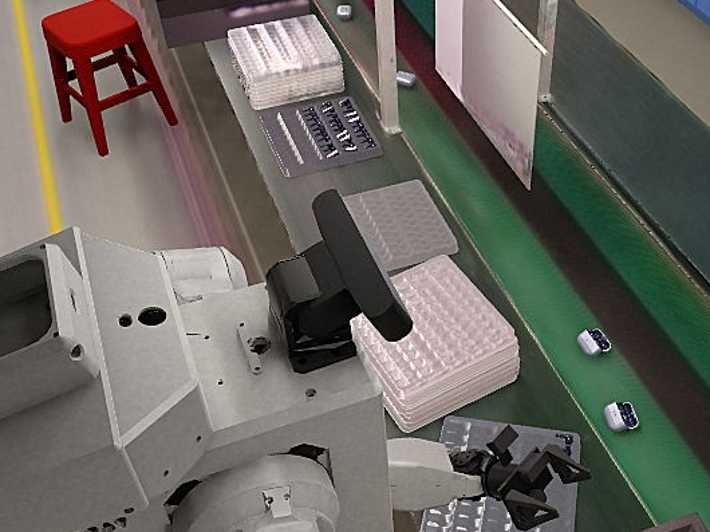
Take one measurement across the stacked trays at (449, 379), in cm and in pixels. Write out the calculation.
True span ≈ 24.9 cm
Endpoints: (402, 405), (516, 344)
Span in the image = √((516 - 402)² + (405 - 344)²) = 129 px
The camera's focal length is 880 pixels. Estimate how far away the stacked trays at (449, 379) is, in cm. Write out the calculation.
Distance from the camera = focal length × true span / span in the image = 880 × 24.9 / 129 = 169.9 cm
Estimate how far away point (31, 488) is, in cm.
65.2
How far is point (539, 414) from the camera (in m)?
1.679
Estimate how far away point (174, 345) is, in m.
0.744
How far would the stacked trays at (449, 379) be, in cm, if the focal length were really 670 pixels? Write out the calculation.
Distance from the camera = focal length × true span / span in the image = 670 × 24.9 / 129 = 129.3 cm
